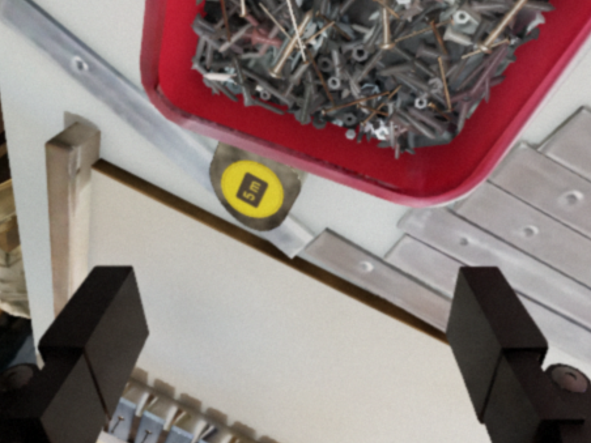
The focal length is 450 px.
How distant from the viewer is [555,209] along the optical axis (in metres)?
0.260

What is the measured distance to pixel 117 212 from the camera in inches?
14.92

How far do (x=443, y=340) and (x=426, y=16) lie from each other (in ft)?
0.843

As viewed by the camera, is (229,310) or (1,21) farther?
(229,310)

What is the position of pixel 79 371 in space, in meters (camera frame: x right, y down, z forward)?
(-0.032, 0.022, 0.068)

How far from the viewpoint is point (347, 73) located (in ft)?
0.675

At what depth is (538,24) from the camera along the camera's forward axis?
17.2 centimetres

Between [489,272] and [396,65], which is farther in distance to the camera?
[396,65]

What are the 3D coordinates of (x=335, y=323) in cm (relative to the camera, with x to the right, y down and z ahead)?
(3.4, 8.7, 38.1)

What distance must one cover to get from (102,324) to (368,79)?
0.170m

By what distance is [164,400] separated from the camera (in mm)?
573

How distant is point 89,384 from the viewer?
7.1 centimetres

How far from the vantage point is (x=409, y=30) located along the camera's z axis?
18.6 cm

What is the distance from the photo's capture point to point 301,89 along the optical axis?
0.726ft

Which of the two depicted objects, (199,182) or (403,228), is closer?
(403,228)

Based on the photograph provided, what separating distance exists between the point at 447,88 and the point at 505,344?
0.157 meters

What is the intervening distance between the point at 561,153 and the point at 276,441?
487mm
